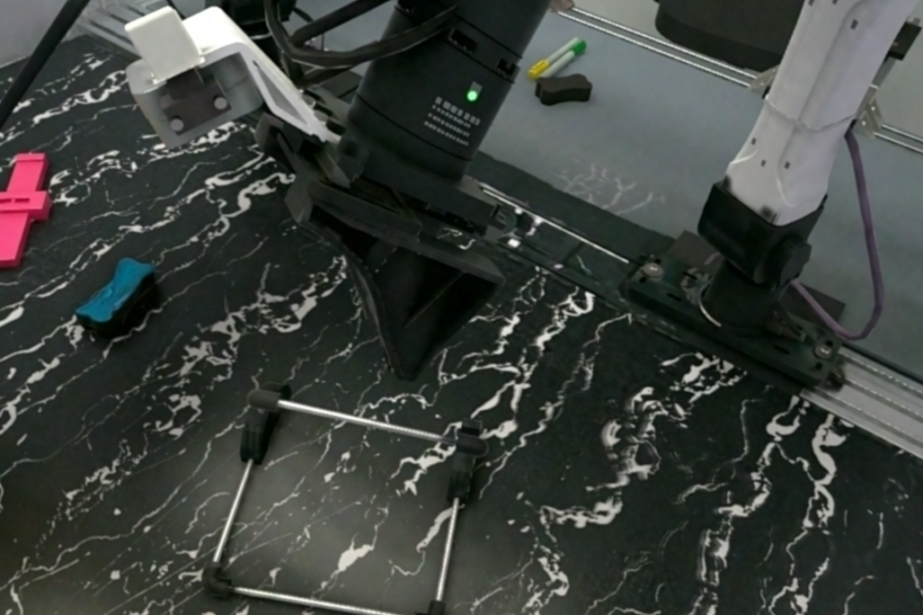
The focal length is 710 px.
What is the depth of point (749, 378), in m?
0.65
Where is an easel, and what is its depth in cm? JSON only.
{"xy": [278, 399], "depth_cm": 42.1}
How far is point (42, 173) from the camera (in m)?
0.71
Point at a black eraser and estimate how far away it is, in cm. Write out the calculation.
Location: (574, 86)
Edge pixels: (534, 92), (592, 87)
Span in pixels = √((592 - 534)² + (92 - 87)²) = 58 px
True span ≈ 7.3 cm
Distance = focal length × true span / span in pixels = 710 × 7.3 / 58 = 89.4 cm
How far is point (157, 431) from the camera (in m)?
0.55
